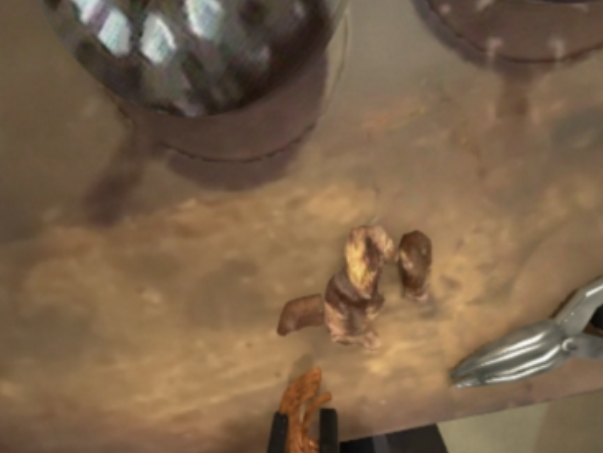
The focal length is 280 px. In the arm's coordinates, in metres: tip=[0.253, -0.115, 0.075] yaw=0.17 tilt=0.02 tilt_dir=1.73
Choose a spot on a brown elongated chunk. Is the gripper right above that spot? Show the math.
Brown elongated chunk: pixel (416, 251)
Where the gripper would land: (313, 322)
Offset right in the image ≈ 0.059 m
Offset up in the image ≈ 0.045 m
Image right, in the arm's axes = (cos(yaw), sin(yaw)) = (cos(0.17), sin(0.17)) = (0.986, 0.169)
Image up, in the arm's axes = (-sin(yaw), cos(yaw)) = (-0.169, 0.986)
Move = offset right × image right + offset up × image up = 0.059 × (0.986, 0.169) + 0.045 × (-0.169, 0.986) = (0.051, 0.054) m
Goal = tip + move = (0.253, -0.115) + (0.051, 0.054) = (0.304, -0.061) m
Length of the move = √(0.051² + 0.054²) = 0.074 m
Lined up (within 0.02 m)? 0.074 ≥ 0.02, so no
